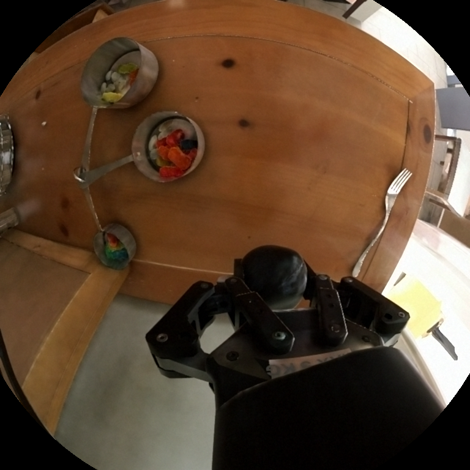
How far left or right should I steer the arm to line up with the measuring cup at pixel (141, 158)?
Left 131 millimetres.

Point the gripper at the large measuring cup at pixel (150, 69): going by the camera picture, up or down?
Up.

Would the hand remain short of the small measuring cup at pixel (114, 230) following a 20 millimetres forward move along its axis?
Yep.

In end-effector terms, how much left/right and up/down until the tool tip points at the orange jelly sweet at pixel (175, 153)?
Left 90 millimetres and up 106 millimetres.

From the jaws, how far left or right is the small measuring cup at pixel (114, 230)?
Left 186 millimetres.

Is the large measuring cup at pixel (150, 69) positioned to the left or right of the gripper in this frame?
Left.

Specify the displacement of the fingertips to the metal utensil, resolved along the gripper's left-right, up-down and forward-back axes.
Right 193 millimetres, up 74 millimetres and forward 55 millimetres.

